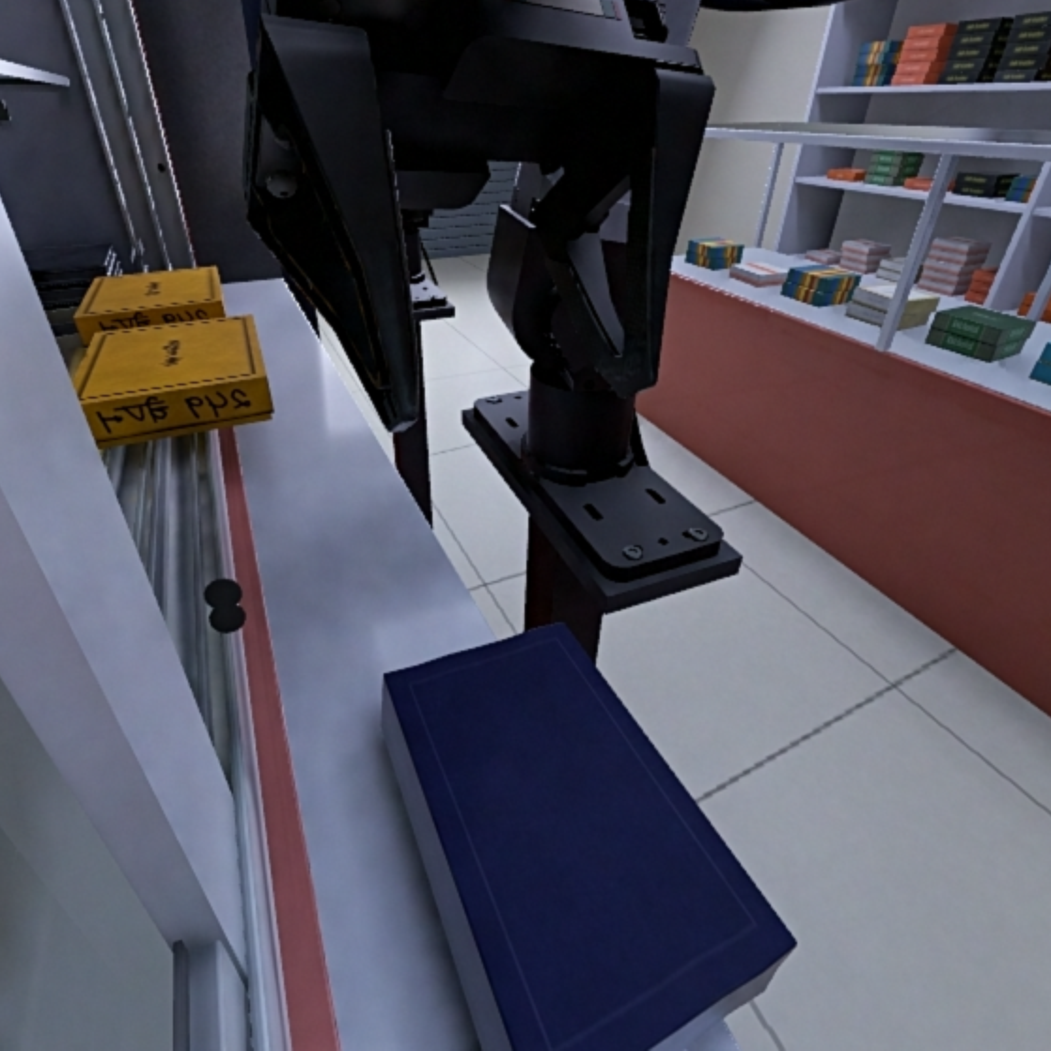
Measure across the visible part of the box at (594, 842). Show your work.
Physical size ≈ 8.3 cm
Edges: (432, 893), (700, 809)
Apparent size = sqrt((700 - 432)^2 + (893 - 809)^2) = 281 px
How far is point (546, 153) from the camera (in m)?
0.19
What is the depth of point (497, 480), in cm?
175.6
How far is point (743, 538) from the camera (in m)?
1.51
